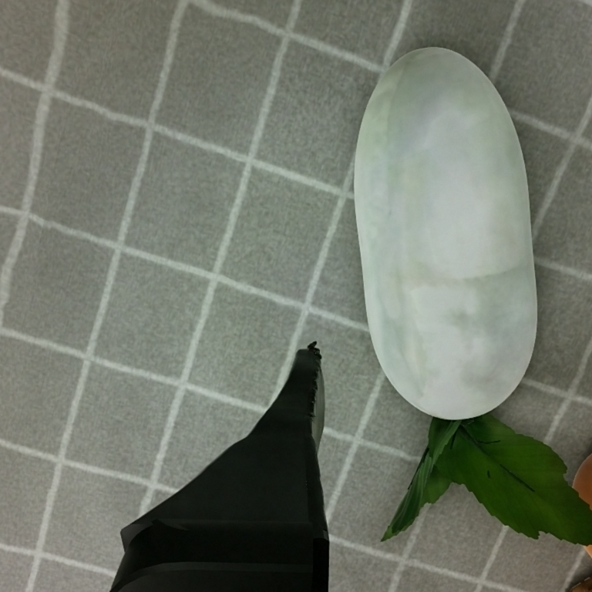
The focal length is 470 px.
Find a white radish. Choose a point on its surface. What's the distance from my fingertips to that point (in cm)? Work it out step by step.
Where the fingertips would meet: pixel (472, 381), depth: about 12.2 cm
White radish: pixel (455, 224), depth: about 14.1 cm
Forward = object depth - fingertip depth = 14.1 - 12.2 = 1.9 cm
Right of the fingertips: about 0.1 cm
Down from the fingertips: about -4.3 cm
Distance = sqrt(forward^2 + right^2 + down^2) = sqrt(1.9^2 + 0.1^2 + (-4.3)^2) = 4.7 cm
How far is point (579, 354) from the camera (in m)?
0.194
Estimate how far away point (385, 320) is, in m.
0.155
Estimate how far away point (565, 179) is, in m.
0.187
